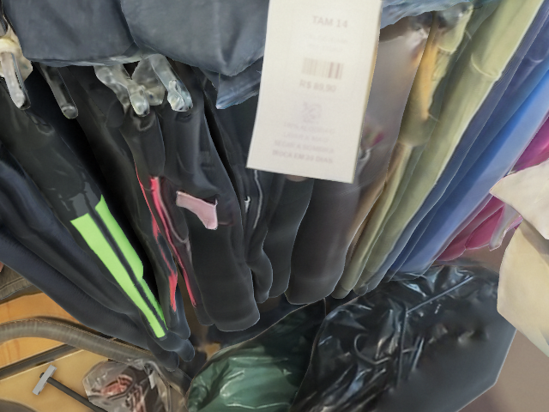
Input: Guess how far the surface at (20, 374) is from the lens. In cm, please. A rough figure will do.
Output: 121 centimeters
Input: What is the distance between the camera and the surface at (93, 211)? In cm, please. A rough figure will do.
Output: 45 centimeters
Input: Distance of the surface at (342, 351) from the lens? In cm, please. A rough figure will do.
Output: 101 centimeters
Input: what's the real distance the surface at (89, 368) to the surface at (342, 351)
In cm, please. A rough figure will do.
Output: 59 centimeters
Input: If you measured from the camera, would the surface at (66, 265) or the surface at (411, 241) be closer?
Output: the surface at (66, 265)
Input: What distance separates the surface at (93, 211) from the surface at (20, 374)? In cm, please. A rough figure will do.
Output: 94 centimeters
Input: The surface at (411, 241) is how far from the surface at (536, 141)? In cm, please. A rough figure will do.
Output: 28 centimeters
